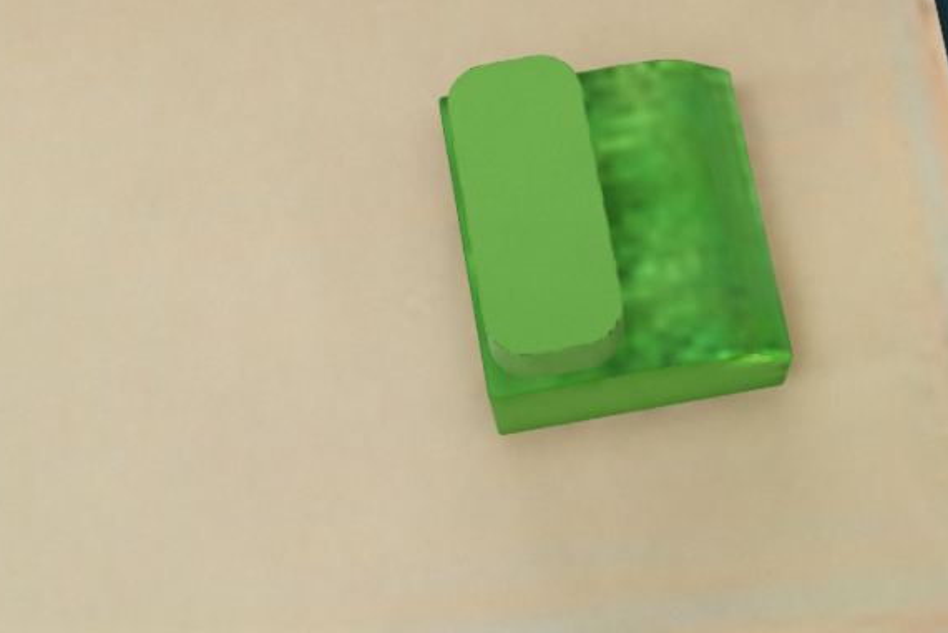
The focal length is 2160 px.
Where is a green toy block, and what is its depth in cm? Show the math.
Location: (560, 264)
Endpoints: (586, 71), (646, 410)
Span in the image = √((646 − 586)² + (410 − 71)²) = 344 px
Real span ≈ 7.0 cm
Depth = focal length × real span / span in the image = 2160 × 7.0 / 344 = 44.0 cm
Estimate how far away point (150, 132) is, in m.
0.474
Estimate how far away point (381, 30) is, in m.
0.480
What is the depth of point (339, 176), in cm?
46.8
